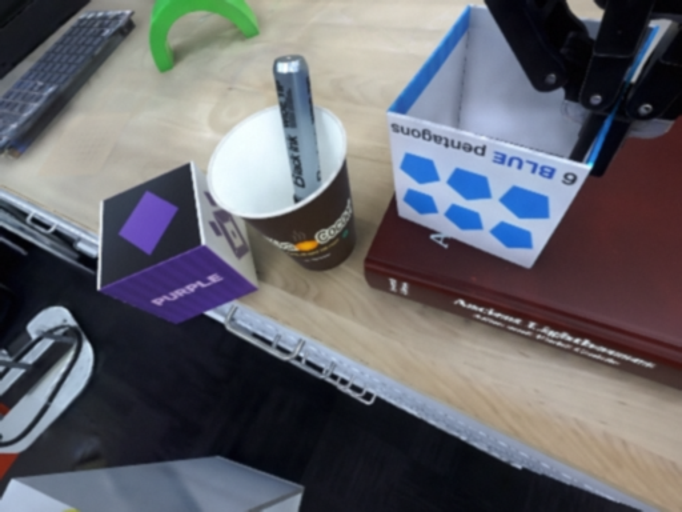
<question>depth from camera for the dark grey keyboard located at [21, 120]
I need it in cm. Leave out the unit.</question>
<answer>48.0</answer>
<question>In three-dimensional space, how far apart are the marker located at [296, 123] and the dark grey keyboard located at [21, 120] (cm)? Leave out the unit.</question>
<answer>50.0</answer>
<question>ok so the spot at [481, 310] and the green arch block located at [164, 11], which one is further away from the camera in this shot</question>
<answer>green arch block located at [164, 11]</answer>
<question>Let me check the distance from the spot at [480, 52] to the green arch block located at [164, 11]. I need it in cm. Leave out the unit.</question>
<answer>41.3</answer>
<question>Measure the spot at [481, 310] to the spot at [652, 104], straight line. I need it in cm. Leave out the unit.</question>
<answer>13.1</answer>
